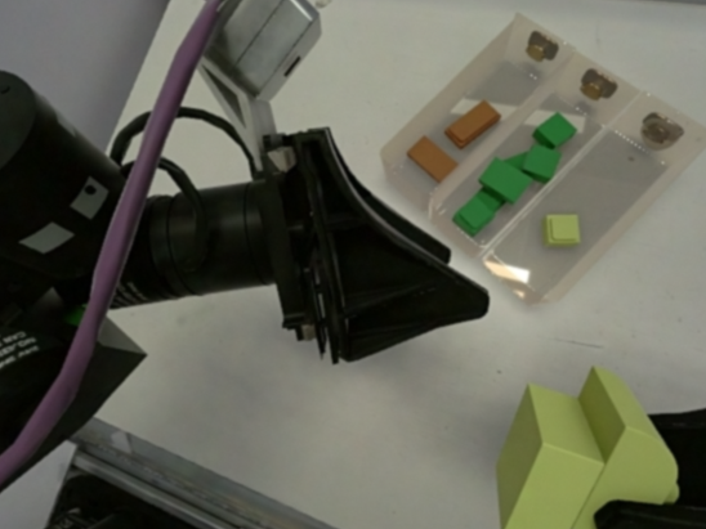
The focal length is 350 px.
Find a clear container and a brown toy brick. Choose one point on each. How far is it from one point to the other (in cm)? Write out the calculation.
Clear container: at (630, 182), depth ~ 40.4 cm
Brown toy brick: at (421, 151), depth ~ 44.0 cm
Gap across the image ~ 23.9 cm
Depth gap = 44.0 - 40.4 = 3.6 cm
Distance = sqrt(gap across the image**2 + depth gap**2) = sqrt(23.9**2 + 3.6**2) = 24.2 cm
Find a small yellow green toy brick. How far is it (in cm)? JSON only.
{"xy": [557, 234], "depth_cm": 38.1}
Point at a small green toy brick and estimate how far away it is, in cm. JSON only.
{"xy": [562, 133], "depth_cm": 40.5}
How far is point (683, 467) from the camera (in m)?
0.14
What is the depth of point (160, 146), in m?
0.10
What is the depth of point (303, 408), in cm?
41.2
